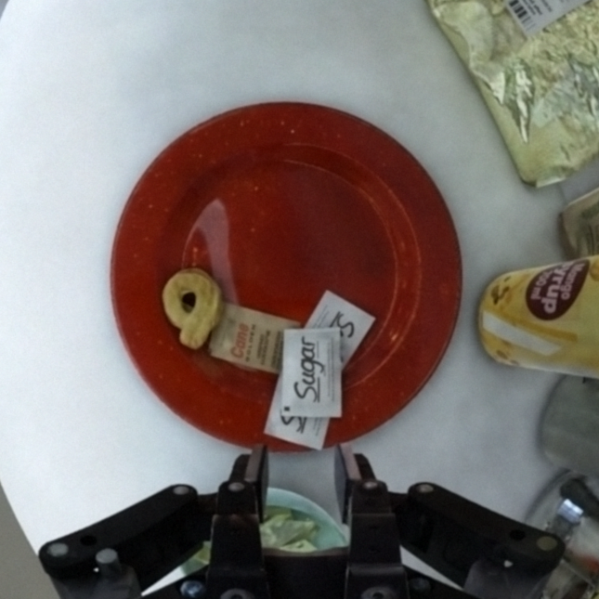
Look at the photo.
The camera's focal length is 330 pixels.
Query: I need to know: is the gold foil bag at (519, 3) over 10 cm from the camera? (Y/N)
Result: Y
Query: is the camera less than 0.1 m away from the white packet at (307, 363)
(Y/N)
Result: N
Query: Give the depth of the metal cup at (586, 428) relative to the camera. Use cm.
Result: roughly 19.7 cm
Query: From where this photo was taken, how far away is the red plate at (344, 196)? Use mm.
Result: roughly 246 mm
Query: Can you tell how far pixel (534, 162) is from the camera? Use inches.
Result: roughly 9.4 in
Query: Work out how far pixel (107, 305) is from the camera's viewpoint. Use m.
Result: roughly 0.232 m
